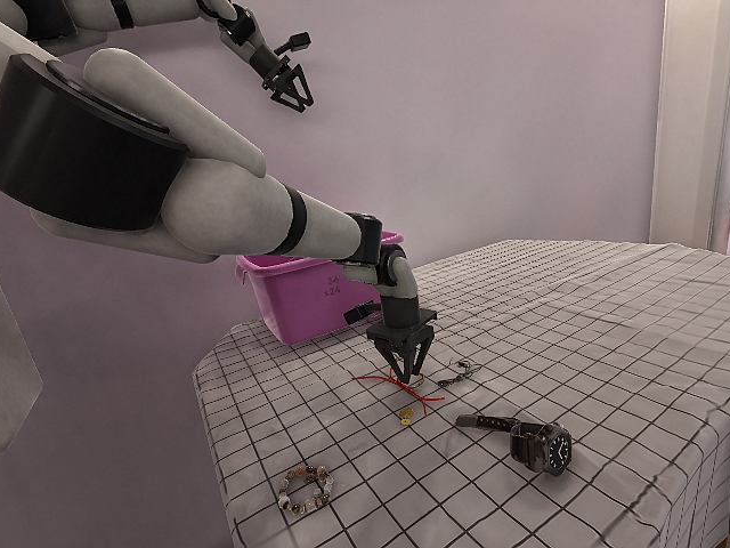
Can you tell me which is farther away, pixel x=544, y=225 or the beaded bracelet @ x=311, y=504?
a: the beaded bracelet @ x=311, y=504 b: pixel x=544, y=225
b
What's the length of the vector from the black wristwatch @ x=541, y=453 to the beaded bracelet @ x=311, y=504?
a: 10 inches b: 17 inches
a
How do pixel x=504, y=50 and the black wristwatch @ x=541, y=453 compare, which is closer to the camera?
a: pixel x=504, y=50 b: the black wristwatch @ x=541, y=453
b
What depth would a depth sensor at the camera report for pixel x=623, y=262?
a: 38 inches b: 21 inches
a
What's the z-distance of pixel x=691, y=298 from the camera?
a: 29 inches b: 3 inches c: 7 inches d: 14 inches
a
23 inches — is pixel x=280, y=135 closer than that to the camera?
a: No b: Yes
a
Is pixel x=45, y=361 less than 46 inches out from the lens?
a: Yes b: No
a
